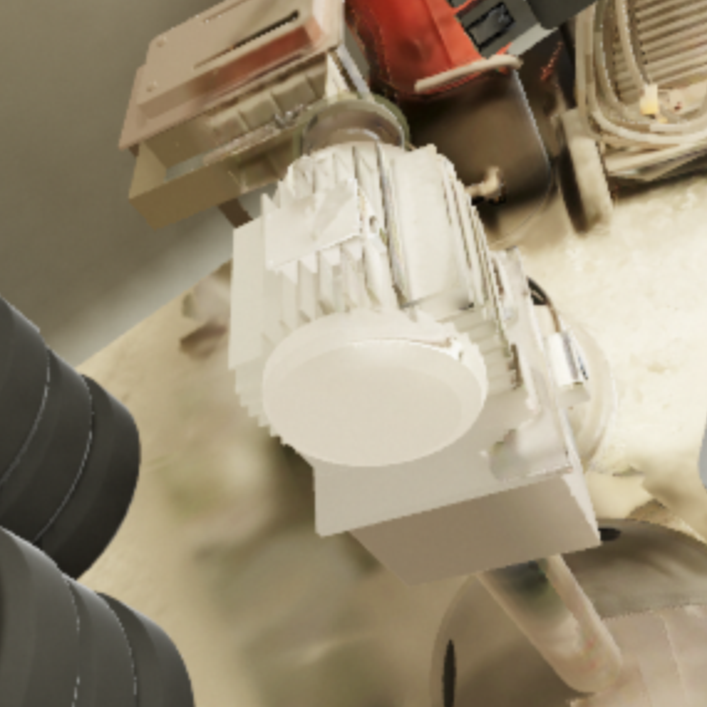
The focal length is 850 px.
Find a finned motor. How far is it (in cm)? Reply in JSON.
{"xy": [353, 289], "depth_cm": 55.6}
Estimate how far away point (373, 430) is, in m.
0.60
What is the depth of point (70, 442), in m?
2.27
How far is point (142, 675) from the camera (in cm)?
187.0
